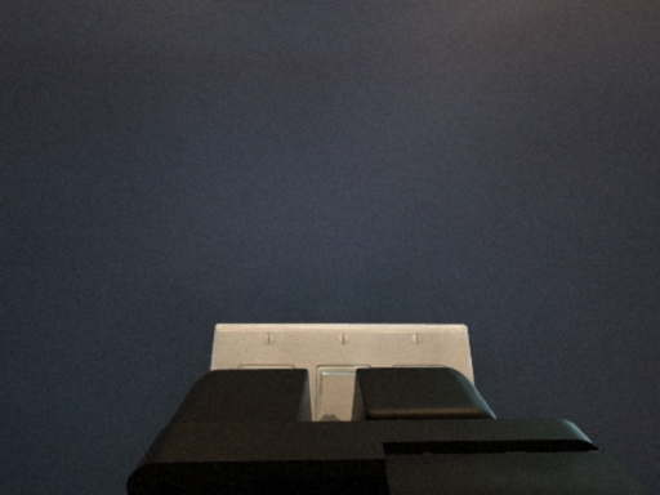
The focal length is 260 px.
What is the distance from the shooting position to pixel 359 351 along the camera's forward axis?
0.517 ft

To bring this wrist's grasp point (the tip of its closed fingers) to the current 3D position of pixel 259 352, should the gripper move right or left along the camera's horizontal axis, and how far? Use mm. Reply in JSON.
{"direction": "left", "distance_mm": 42}

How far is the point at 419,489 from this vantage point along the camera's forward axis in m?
0.029

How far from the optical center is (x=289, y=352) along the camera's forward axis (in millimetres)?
156

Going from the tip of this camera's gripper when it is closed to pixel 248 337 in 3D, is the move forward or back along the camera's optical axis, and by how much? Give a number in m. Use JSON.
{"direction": "forward", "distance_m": 0.020}

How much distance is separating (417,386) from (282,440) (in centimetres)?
2.3

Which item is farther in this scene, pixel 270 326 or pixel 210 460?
pixel 270 326

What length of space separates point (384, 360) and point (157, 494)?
14.1cm

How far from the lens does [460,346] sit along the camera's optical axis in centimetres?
16.0

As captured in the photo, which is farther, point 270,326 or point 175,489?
point 270,326

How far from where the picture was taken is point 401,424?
0.114ft

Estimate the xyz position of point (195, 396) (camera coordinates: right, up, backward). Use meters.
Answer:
(-0.021, -0.024, -0.041)

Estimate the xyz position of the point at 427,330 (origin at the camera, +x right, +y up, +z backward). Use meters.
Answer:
(0.061, -0.052, -0.162)

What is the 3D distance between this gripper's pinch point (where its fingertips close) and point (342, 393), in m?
0.016

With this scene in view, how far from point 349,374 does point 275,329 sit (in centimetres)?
5.2

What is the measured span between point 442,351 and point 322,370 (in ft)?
0.245

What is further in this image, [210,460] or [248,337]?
[248,337]

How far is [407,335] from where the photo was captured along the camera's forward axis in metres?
0.160

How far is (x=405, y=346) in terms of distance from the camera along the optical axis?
0.521 feet

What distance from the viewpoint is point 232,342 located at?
0.514 ft

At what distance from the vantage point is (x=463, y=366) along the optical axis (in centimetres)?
15.7

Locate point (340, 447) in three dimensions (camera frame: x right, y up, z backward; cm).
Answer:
(0.1, -2.5, -3.2)

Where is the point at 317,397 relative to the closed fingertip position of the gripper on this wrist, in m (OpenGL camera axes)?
(-0.006, 0.006, -0.012)

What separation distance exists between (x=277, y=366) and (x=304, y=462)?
5.30 inches

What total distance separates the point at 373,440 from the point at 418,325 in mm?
145
